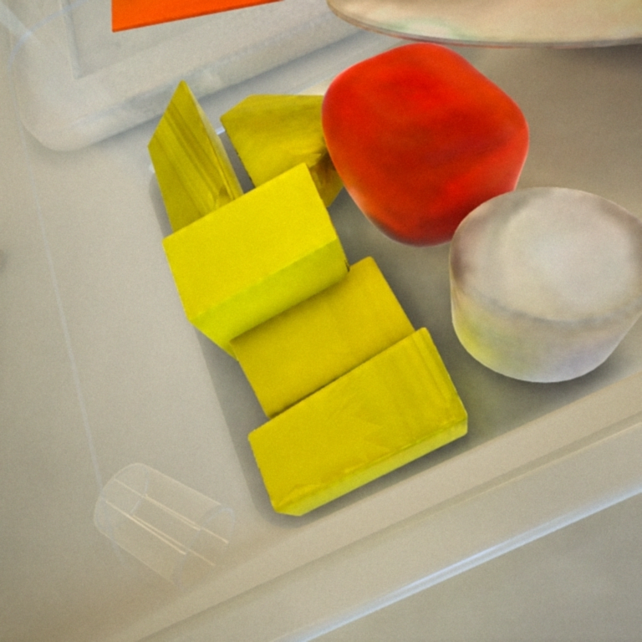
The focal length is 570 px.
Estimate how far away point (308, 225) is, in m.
0.152
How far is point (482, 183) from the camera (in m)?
0.151
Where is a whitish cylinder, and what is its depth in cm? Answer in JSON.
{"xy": [557, 256], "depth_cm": 12.6}
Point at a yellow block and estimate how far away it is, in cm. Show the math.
Position in the image: (308, 463)
Opposite edges: (260, 472), (450, 377)
Size in the image = √((450 - 260)² + (472 - 377)²) = 212 px
Actual size ≈ 5.6 cm
Distance = focal length · actual size / size in the image = 570 · 5.6 / 212 = 15.1 cm
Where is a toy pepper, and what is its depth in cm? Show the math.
Position in the image: (402, 108)
Opposite edges: (349, 194), (490, 80)
Size in the image = √((490 - 349)² + (194 - 80)²) = 181 px
Actual size ≈ 5.0 cm
Distance = focal length · actual size / size in the image = 570 · 5.0 / 181 = 15.7 cm
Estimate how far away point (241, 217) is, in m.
0.158
